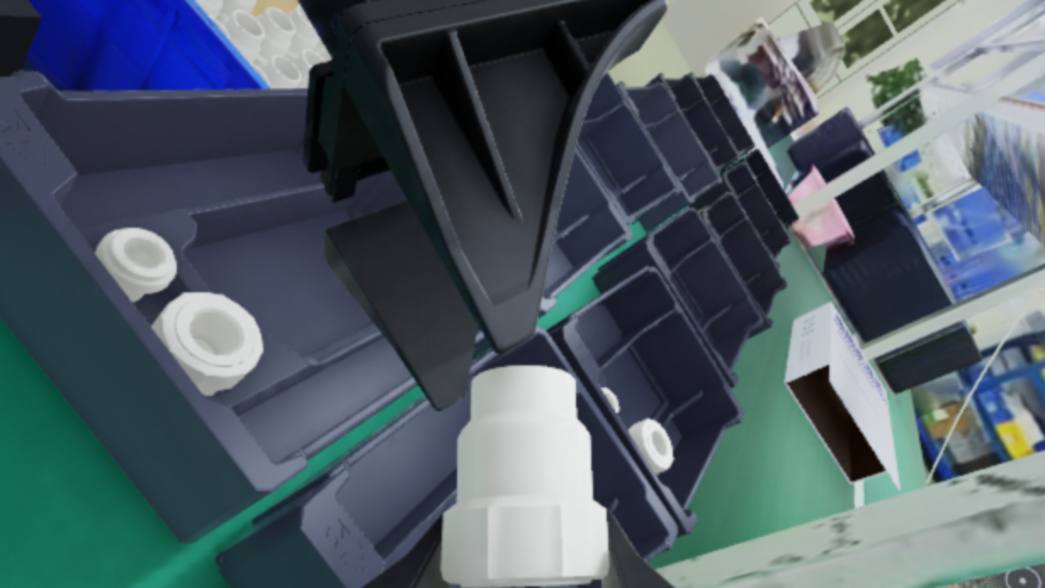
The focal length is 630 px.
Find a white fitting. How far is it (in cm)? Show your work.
Position in the image: (522, 469)
Edges: (518, 365), (525, 585)
Size in the image = √((525 − 518)² + (585 − 365)²) = 220 px
True size ≈ 5.6 cm
Depth = focal length × true size / size in the image = 630 × 5.6 / 220 = 16.0 cm
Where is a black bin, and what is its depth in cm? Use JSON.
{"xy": [711, 305], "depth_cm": 95.7}
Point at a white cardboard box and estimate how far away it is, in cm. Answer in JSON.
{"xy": [813, 361], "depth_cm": 116.5}
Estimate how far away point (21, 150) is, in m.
0.25
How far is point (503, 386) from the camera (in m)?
0.17
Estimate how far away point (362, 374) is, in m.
0.43
